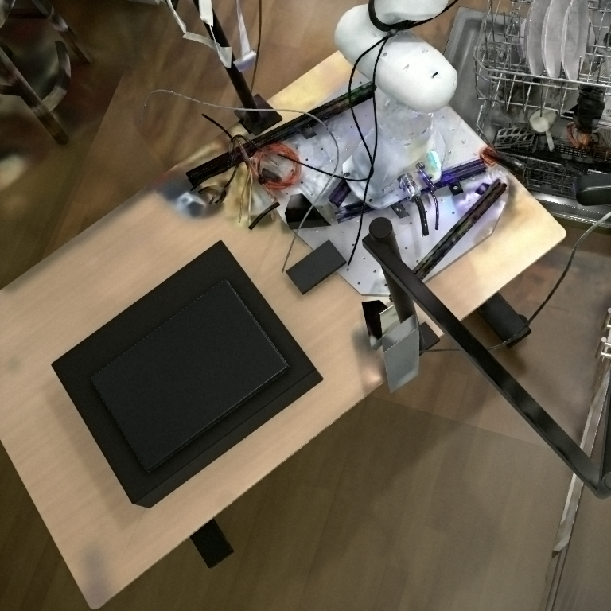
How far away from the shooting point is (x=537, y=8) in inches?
77.15

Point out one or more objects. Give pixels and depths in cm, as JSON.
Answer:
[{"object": "black slab", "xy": [149, 386], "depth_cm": 172.7}]

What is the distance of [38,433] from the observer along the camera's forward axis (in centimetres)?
186.5

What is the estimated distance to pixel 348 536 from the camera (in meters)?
2.370

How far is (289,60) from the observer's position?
290.7 cm

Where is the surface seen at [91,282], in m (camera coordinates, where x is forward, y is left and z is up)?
(1.958, 0.482, 0.051)

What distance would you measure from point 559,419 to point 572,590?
1.024 meters

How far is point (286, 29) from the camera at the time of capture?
295.0 centimetres

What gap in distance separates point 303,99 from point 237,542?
1.229 metres

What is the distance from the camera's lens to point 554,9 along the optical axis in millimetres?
1948

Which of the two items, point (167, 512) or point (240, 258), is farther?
point (240, 258)

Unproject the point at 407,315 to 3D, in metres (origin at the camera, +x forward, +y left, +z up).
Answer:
(1.526, -0.179, -0.017)

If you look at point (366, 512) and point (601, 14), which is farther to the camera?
point (366, 512)

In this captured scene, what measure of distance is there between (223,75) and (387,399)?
1.258 metres

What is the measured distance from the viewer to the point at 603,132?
2.230 metres

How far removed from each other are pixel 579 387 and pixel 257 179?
1084 millimetres

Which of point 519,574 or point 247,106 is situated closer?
point 247,106

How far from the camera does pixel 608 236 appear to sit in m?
2.489
